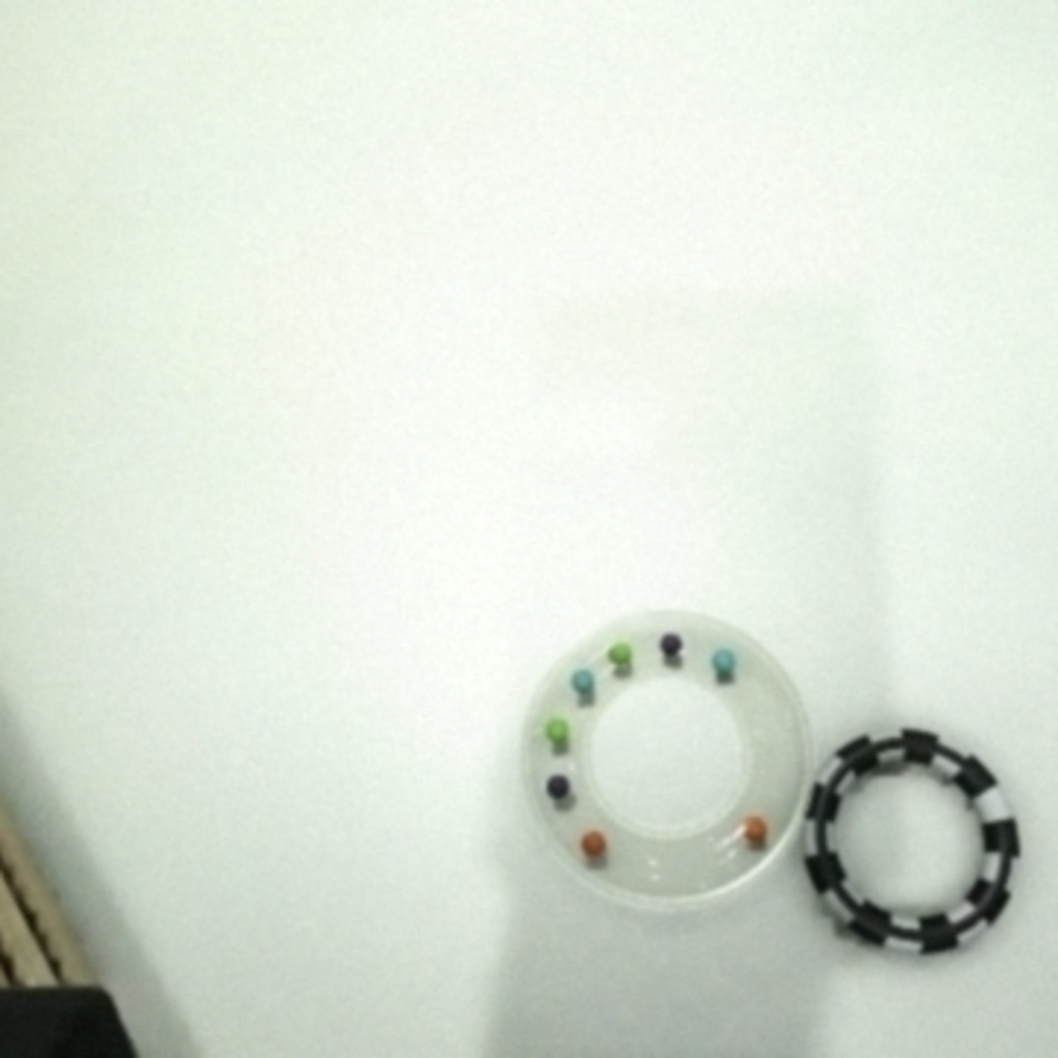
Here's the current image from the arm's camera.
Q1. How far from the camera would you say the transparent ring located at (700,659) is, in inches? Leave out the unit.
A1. 11.6

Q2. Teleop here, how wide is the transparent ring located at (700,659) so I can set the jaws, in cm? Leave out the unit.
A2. 8.1

